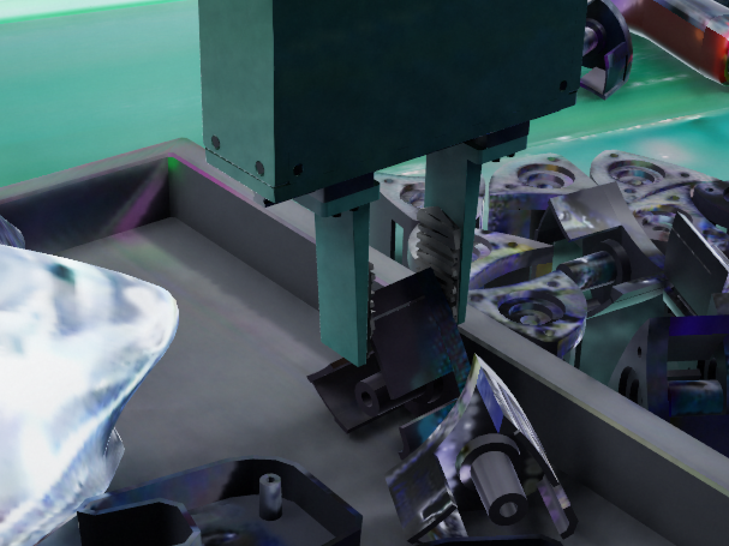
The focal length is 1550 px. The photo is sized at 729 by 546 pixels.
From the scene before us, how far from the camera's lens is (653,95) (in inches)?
40.32

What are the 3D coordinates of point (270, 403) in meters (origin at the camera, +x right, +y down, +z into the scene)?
(-0.041, 0.057, 0.678)

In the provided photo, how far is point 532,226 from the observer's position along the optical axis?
820mm

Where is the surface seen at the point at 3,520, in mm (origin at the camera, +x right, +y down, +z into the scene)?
(-126, 86, 546)

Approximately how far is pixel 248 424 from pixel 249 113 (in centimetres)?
18.0

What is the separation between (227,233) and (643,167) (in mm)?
227

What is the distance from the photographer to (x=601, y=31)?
102.4 centimetres

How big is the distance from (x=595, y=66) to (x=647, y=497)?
500 millimetres

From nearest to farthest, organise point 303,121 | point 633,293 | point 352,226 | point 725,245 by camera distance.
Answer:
point 303,121 → point 352,226 → point 633,293 → point 725,245

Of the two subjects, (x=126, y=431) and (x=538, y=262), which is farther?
(x=538, y=262)

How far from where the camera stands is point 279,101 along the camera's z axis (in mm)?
516

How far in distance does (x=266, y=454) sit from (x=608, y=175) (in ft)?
0.890

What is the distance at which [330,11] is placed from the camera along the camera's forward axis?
51.5cm

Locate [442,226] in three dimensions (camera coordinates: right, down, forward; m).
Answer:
(0.031, -0.019, 0.621)

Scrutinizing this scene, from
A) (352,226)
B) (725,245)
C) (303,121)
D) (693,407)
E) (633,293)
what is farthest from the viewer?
(725,245)

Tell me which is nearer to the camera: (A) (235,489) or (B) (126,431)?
(A) (235,489)

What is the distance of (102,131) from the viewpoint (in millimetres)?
951

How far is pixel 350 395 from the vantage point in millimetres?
662

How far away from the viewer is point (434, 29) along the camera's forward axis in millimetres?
549

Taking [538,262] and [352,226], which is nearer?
[352,226]

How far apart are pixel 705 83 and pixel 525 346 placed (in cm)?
45.5

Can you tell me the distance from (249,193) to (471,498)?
0.763 ft

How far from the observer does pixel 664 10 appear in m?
1.074
